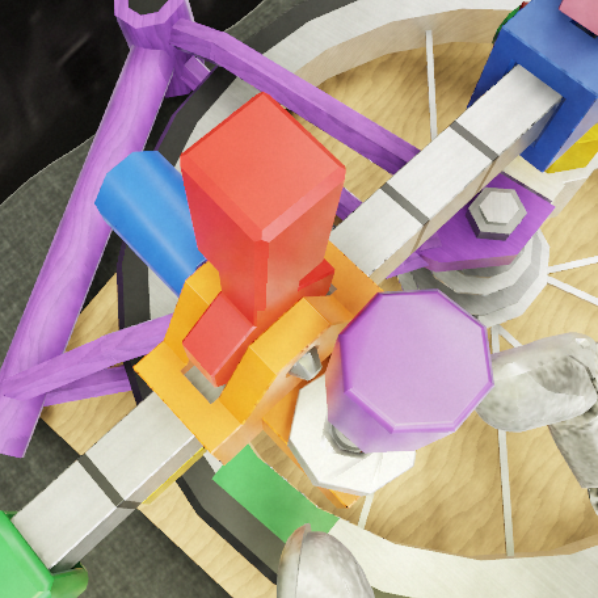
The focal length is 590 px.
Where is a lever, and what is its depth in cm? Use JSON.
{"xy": [259, 171], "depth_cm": 5.7}
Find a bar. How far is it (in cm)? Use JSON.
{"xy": [438, 180], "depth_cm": 11.8}
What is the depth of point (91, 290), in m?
0.30
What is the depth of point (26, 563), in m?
0.10
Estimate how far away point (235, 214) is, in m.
0.06
